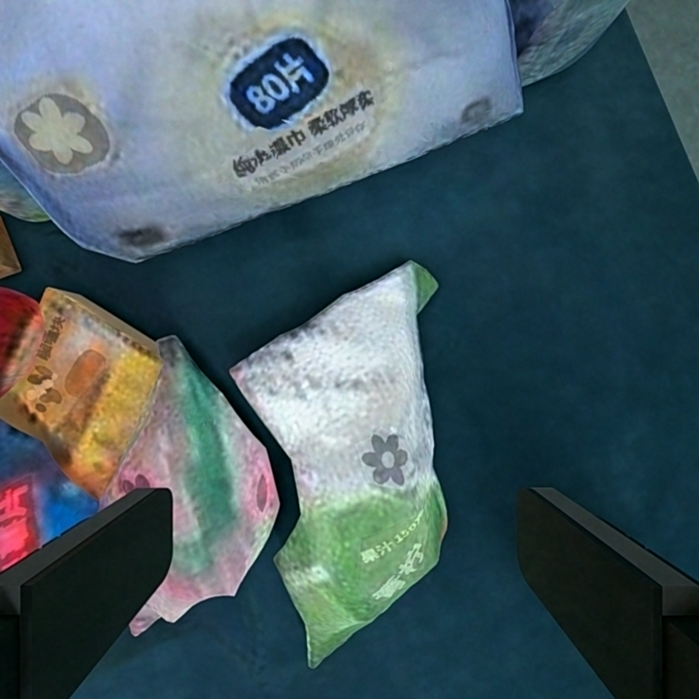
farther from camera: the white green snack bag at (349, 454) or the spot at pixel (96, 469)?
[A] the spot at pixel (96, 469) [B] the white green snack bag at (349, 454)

A

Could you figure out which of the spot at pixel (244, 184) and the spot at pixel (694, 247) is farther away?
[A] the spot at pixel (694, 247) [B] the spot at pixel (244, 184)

A

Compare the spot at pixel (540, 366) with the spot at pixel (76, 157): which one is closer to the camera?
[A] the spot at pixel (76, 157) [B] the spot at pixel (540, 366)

A

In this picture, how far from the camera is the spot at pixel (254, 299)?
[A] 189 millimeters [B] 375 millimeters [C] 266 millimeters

A

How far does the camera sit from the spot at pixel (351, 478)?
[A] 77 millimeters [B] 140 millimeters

B

